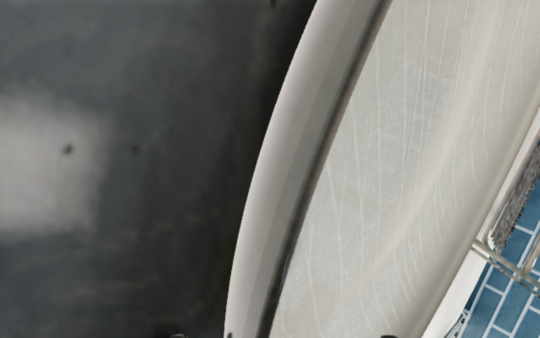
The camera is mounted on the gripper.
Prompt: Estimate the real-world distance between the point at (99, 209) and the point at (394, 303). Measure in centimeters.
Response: roughly 16.0 centimeters

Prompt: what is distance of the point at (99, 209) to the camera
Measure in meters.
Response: I'd say 0.067 meters.

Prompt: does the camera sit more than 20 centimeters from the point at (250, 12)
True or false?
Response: false

